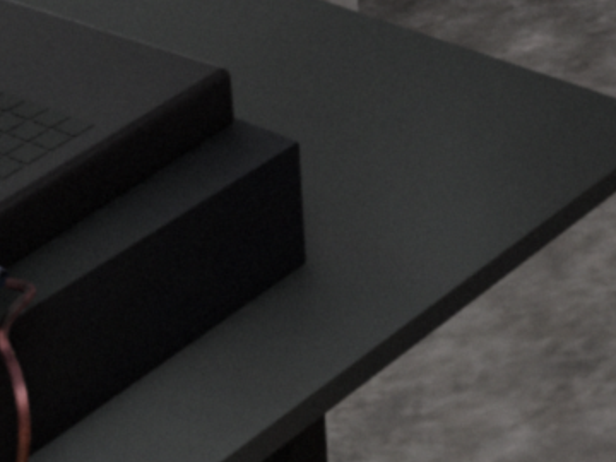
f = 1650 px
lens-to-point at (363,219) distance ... 44 inches
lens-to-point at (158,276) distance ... 38 inches
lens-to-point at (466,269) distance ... 42 inches
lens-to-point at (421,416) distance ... 92 inches
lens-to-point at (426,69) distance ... 51 inches
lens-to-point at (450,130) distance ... 48 inches
